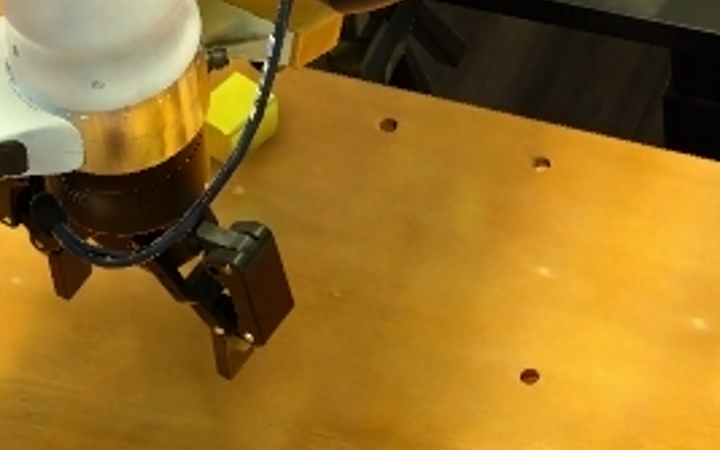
<question>Find the depth of pixel 300,189. In m, please. Number only.</question>
<answer>3.32</answer>
<question>Give the depth of pixel 308,251 relative to the camera. In m, please. Number only.</question>
<answer>3.29</answer>
<question>Work out how far pixel 287,265 is from the camera's viewpoint. In m, please. Number only.</question>
<answer>3.29</answer>
<question>Give an estimate of the distance between pixel 308,251 and pixel 246,373. In m, please. Number only.</question>
<answer>0.08</answer>
<question>Quick one: depth of pixel 262,146 (m)? Number only.</question>
<answer>3.34</answer>
<question>Range to pixel 513,316 (m)? Number only.</question>
<answer>3.26</answer>
<question>Estimate the real-world distance between pixel 262,146 and pixel 287,265. In m, please. Number only.</question>
<answer>0.08</answer>
<question>does pixel 246,373 exceed 2.4 m in distance from the camera
Reply YES or NO.</question>
<answer>YES</answer>
